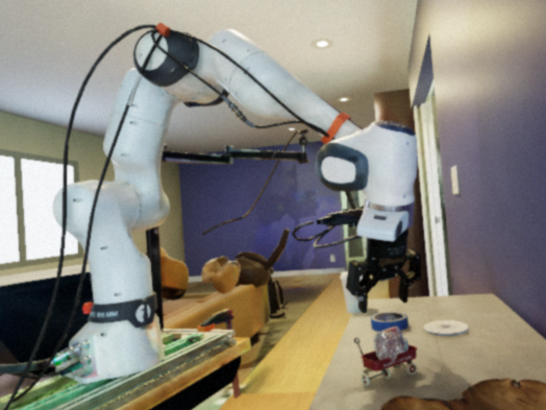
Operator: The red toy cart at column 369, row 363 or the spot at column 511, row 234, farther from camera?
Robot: the spot at column 511, row 234
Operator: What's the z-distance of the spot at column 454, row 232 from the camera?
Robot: 1707 mm
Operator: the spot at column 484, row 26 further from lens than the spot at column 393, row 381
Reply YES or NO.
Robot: YES
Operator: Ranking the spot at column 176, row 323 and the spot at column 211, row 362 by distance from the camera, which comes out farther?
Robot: the spot at column 176, row 323
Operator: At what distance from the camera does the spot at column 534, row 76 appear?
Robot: 684 mm
